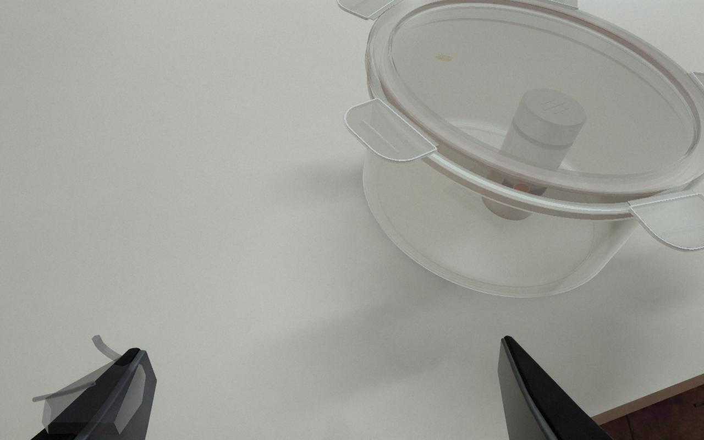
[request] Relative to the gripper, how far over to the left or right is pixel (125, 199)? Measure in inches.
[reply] Maybe 4.3 inches to the left.
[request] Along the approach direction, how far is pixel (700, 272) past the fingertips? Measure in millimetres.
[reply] Something like 157 millimetres.
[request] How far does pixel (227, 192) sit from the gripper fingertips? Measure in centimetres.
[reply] Approximately 18.9 centimetres.
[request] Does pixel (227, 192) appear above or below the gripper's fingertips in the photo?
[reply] Pixel (227, 192) appears above the gripper's fingertips in the photo.
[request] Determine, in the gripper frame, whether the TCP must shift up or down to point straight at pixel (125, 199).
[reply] Go down.
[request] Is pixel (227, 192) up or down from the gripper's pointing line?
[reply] Shift down.
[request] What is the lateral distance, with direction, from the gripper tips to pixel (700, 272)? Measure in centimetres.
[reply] 19.4 centimetres to the right, roughly.
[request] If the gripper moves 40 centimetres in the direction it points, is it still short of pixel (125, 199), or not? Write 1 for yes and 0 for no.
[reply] 0
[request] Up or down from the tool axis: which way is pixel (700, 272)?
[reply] You'd move down.
